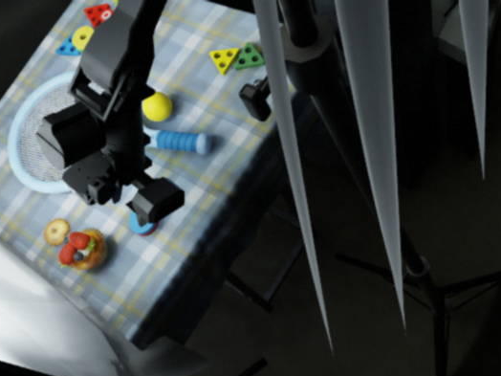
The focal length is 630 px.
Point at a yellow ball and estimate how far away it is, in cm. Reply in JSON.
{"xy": [153, 106], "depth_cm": 99.3}
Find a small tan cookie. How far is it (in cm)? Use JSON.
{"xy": [56, 230], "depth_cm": 101.0}
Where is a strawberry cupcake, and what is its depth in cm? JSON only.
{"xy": [86, 256], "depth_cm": 92.9}
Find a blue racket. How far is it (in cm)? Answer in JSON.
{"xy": [18, 123], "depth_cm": 110.4}
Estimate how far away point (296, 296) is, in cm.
163.9
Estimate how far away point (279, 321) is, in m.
1.628
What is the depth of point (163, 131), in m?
0.996
